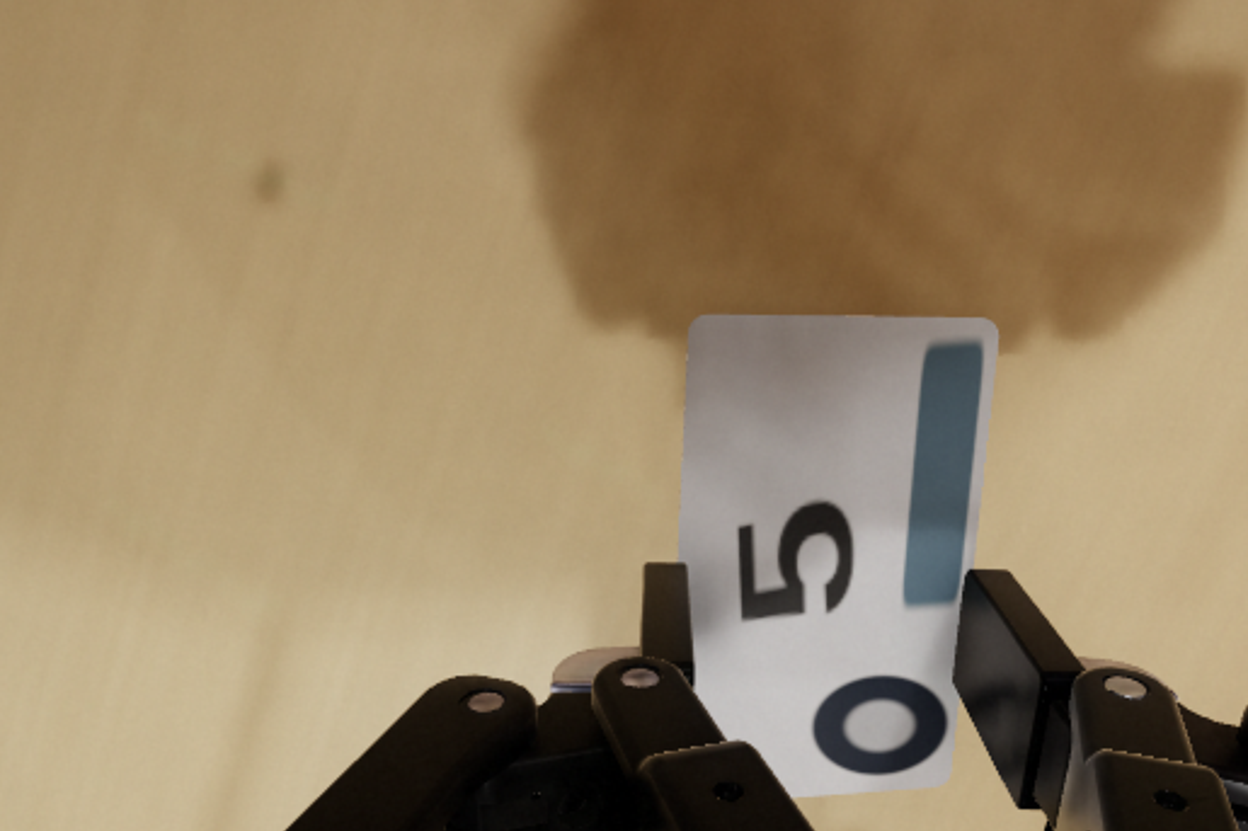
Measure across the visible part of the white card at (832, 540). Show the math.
Physical span ≈ 8.3 cm
Edge pixels: (821, 794), (843, 315)
Apparent span = sqrt((843 - 821)^2 + (794 - 315)^2) = 480 px
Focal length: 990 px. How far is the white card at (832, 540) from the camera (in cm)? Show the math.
Distance from the camera = focal length * physical span / apparent span = 990 * 8.3 / 480 = 17.1 cm
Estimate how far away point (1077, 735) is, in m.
0.116
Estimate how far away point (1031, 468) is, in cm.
23.1
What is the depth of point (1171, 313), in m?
0.223
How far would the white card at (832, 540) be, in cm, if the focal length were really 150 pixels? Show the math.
Distance from the camera = focal length * physical span / apparent span = 150 * 8.3 / 480 = 2.6 cm
